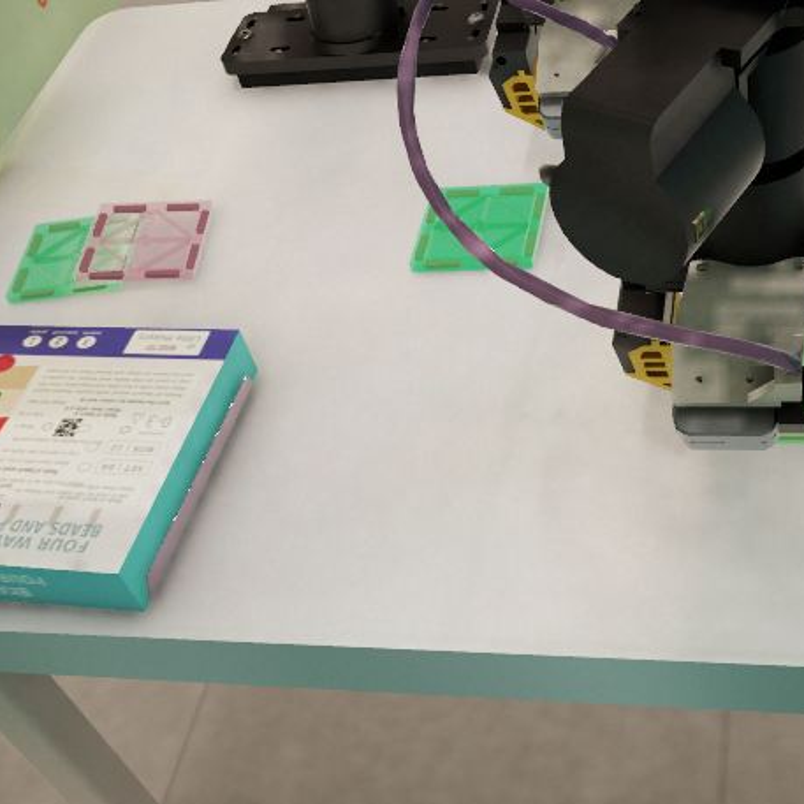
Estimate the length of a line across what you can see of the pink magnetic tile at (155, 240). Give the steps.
Real span ≈ 7.7 cm
Opposite edges: (84, 243), (205, 239)
Span in the image = √((205 − 84)² + (243 − 239)²) = 121 px
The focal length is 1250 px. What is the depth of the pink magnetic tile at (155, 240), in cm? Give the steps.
Depth = focal length × real span / span in the image = 1250 × 7.7 / 121 = 79.5 cm
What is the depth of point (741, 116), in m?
0.442
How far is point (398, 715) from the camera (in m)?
1.395
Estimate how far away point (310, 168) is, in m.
0.834
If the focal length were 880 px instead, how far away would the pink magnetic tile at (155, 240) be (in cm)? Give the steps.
Depth = focal length × real span / span in the image = 880 × 7.7 / 121 = 56.0 cm
